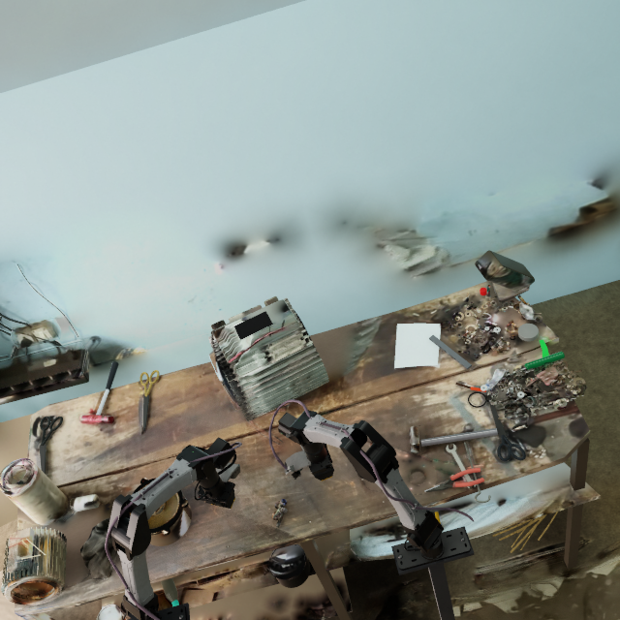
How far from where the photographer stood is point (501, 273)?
240.9 cm

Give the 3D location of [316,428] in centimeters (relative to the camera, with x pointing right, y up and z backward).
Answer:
(1.6, -30.8, -190.1)

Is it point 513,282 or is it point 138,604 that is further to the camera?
point 513,282

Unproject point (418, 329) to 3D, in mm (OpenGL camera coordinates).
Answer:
(377, -69, -2537)

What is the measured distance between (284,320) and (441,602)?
977mm

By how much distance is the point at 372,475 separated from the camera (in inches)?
69.71

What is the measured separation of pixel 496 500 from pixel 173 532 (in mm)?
1042

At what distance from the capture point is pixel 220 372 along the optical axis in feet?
7.492

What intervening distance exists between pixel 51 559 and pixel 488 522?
1.342 m

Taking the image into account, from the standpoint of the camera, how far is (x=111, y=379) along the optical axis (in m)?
2.693

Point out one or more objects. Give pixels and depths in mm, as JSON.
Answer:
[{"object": "cream roll", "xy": [29, 498], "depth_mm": 2230}, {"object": "big grey-green motor housing", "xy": [263, 344], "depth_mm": 2257}, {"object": "white rectangular sheet", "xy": [418, 352], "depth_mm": 2477}]

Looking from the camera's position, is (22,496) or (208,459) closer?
(208,459)

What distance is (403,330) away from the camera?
8.355 feet

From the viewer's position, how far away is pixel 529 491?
239.9cm

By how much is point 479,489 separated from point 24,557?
4.271 ft

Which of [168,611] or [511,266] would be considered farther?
[511,266]

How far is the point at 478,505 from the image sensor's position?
2.406 m

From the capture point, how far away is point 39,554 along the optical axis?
6.867ft
